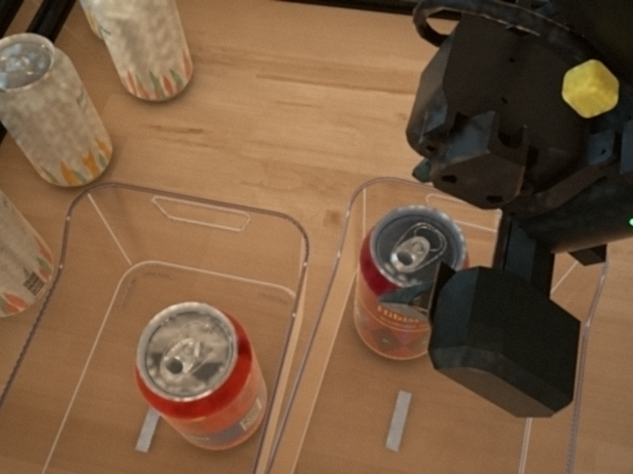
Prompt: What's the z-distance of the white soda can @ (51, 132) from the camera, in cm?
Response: 46.2 centimetres.

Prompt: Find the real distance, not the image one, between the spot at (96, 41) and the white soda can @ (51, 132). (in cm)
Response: 19.4 centimetres.

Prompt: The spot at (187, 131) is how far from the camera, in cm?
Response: 56.0 centimetres.

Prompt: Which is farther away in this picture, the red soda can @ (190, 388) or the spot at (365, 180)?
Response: The spot at (365, 180).

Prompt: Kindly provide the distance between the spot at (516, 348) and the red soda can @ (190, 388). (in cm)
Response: 17.4 centimetres.

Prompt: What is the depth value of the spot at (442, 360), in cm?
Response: 23.4 centimetres.

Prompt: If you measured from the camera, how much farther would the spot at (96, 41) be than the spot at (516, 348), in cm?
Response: 38.9 centimetres.

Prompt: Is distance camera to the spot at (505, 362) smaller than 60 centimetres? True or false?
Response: True.

